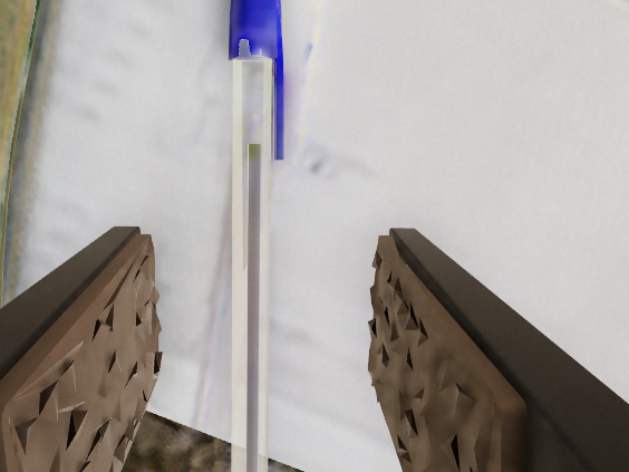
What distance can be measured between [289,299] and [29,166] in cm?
6.2

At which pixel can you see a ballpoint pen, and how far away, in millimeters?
(258, 271), 105 millimeters

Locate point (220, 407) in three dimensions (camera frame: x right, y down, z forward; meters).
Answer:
(-0.021, 0.039, 0.115)

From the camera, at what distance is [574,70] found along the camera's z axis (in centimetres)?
11.4

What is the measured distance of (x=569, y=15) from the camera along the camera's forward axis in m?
0.112

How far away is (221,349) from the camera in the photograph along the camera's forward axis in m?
0.113

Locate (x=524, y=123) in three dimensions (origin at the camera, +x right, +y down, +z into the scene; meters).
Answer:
(0.047, -0.025, 0.114)

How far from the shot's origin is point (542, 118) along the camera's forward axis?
11.4cm

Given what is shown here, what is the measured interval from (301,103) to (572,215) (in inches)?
2.62

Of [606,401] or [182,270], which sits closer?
[606,401]

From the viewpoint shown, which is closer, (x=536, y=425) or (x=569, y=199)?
(x=536, y=425)

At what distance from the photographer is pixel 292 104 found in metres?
0.109

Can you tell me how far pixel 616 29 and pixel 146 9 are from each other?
0.334 feet

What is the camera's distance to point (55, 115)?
0.103 metres

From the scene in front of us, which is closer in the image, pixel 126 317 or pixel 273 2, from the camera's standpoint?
pixel 126 317

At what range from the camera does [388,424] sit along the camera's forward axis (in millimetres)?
70

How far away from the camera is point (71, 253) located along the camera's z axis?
4.21 inches
